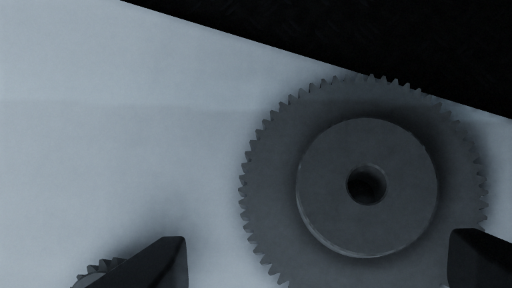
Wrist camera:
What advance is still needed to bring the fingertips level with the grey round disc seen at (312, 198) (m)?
0.033 meters or so.
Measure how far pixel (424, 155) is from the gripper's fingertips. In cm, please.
roughly 4.7 centimeters
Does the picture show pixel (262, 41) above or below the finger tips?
Pixel (262, 41) appears above the finger tips in the picture.
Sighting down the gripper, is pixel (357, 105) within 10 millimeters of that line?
no
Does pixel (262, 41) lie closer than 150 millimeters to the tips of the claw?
yes
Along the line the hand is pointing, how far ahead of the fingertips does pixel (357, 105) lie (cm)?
Around 5.5 centimeters to go.
